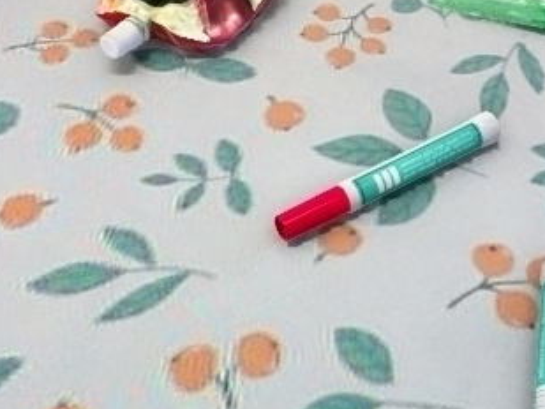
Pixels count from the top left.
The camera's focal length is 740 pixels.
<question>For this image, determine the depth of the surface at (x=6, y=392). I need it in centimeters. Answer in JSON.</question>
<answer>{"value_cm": 32.5}</answer>
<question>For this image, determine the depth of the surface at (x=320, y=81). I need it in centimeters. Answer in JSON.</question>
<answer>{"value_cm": 46.1}</answer>
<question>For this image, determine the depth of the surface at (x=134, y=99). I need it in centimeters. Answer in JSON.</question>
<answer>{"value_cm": 45.7}</answer>
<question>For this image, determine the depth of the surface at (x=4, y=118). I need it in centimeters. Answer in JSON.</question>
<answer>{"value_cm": 45.0}</answer>
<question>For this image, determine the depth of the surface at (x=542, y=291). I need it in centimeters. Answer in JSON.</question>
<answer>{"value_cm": 33.4}</answer>
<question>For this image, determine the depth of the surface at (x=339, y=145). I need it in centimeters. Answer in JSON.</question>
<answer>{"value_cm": 42.2}</answer>
